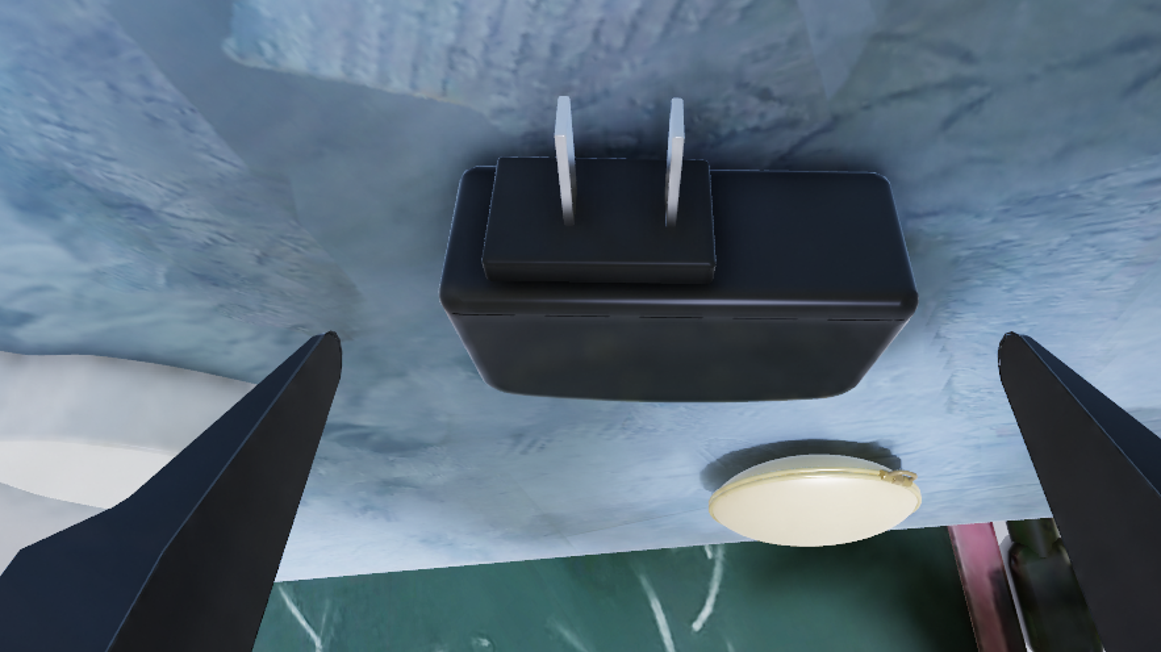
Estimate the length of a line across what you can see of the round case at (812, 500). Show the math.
Real span ~ 5.5 cm
Opposite edges: (709, 500), (921, 500)
Span in pixels = 921 - 709 = 212 px
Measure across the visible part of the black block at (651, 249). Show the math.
Real span ~ 5.9 cm
Opposite edges: (447, 245), (908, 256)
Span in pixels = sqrt((908 - 447)**2 + (256 - 245)**2) = 461 px
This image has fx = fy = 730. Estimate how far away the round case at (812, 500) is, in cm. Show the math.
Depth = focal length * real span / span in pixels = 730 * 5.5 / 212 = 18.9 cm
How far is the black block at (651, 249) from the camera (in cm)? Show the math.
Depth = focal length * real span / span in pixels = 730 * 5.9 / 461 = 9.3 cm
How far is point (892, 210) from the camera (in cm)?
9.9
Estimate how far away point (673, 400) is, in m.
0.113
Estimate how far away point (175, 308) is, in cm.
13.7
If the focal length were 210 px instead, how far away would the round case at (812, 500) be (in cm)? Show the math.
Depth = focal length * real span / span in pixels = 210 * 5.5 / 212 = 5.4 cm
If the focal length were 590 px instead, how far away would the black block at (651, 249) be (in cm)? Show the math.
Depth = focal length * real span / span in pixels = 590 * 5.9 / 461 = 7.6 cm
